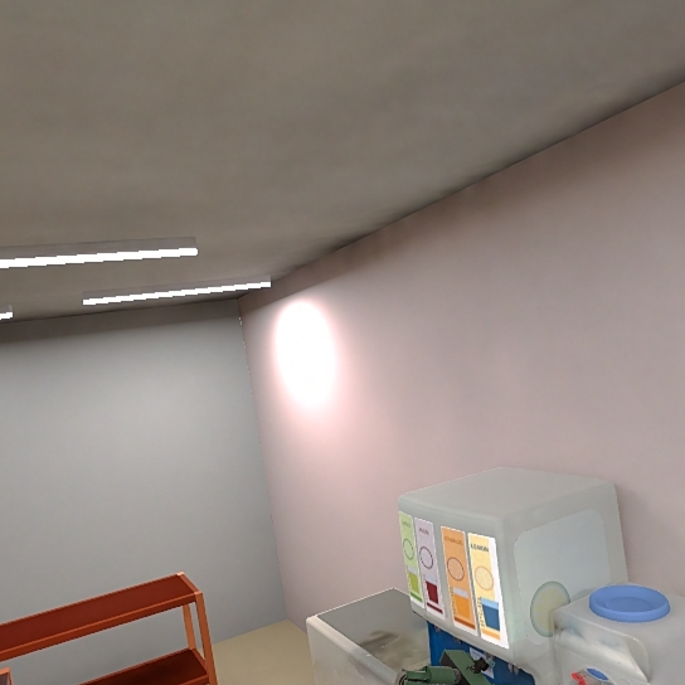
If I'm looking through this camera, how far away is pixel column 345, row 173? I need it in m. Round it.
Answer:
2.1 m
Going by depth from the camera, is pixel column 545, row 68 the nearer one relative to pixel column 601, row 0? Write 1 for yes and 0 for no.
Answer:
0
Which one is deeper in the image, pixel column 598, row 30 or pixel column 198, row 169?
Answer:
pixel column 198, row 169
